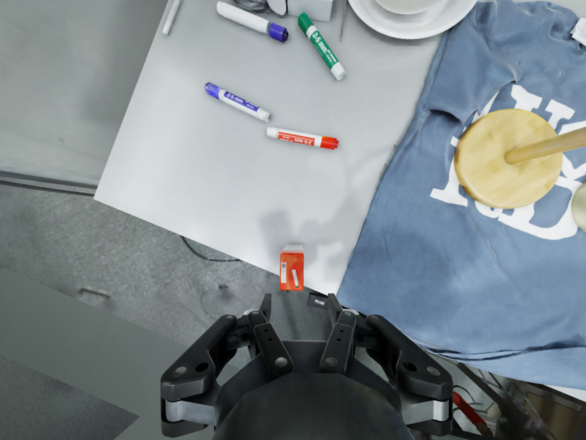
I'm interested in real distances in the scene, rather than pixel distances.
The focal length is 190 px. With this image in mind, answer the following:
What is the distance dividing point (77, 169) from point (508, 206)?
133.4 centimetres

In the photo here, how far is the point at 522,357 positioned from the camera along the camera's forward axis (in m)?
0.31

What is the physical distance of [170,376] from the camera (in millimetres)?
88

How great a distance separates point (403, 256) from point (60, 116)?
3.788 feet

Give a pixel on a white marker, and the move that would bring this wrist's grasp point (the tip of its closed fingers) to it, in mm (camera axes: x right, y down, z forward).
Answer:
(240,15), offset (-96, -429, 120)

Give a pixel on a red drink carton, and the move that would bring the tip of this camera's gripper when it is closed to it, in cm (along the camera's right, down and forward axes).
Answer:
(294,259), offset (-0.5, -3.3, 5.2)

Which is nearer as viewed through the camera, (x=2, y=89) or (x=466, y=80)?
(x=466, y=80)

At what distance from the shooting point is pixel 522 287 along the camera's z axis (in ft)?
1.04

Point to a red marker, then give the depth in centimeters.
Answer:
(305, 140), 31.1 centimeters

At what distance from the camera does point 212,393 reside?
3.50 inches

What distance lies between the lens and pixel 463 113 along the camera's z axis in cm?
28.4

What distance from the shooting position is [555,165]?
0.30 metres

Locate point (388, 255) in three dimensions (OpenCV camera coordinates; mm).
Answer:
(166, 61, 322)

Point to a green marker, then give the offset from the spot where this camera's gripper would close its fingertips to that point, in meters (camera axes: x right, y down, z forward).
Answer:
[329, 59], offset (0.055, -0.351, 0.116)

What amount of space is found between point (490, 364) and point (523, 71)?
0.50 meters

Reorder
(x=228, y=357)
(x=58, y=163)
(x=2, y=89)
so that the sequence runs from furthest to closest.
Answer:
(x=58, y=163)
(x=2, y=89)
(x=228, y=357)

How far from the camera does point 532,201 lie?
30.2cm

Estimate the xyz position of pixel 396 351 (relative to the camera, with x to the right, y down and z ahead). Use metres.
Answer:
(0.062, 0.078, 0.110)

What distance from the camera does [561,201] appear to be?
0.31m

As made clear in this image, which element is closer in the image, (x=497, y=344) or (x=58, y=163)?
(x=497, y=344)

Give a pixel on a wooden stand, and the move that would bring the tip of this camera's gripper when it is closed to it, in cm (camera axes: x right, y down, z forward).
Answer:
(494, 162), offset (32.2, -17.7, 11.0)

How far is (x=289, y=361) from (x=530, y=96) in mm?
536
